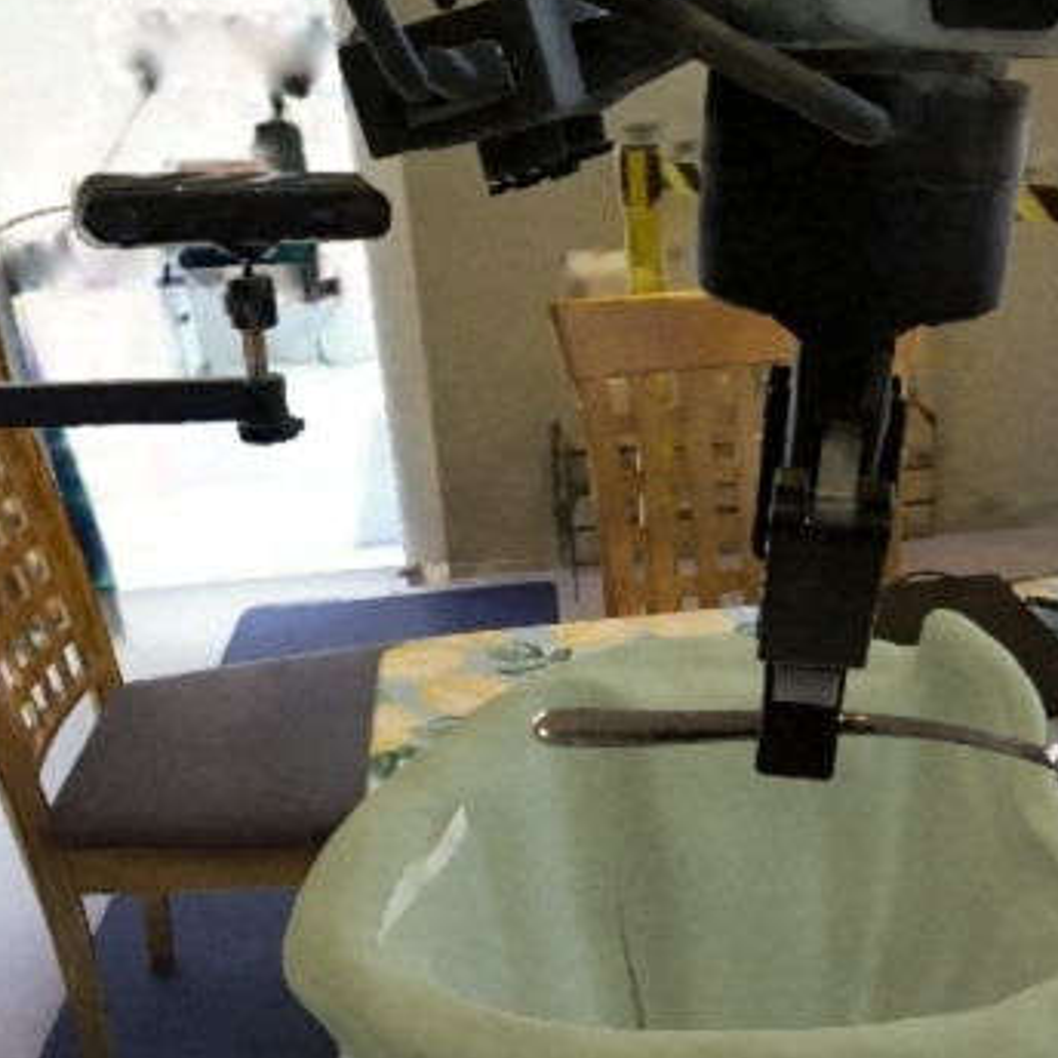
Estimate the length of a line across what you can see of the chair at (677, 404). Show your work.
Physical span ≈ 34.4 cm
Opposite edges: (667, 292), (694, 595)
Apparent span = √((694 - 667)² + (595 - 292)²) = 304 px
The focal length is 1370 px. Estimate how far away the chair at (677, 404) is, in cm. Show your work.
Depth = focal length × physical span / apparent span = 1370 × 34.4 / 304 = 155.0 cm
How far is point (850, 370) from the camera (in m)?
0.309
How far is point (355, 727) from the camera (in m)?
1.639
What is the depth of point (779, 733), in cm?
37.5
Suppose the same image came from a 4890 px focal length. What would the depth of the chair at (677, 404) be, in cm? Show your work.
Depth = focal length × physical span / apparent span = 4890 × 34.4 / 304 = 553.3 cm
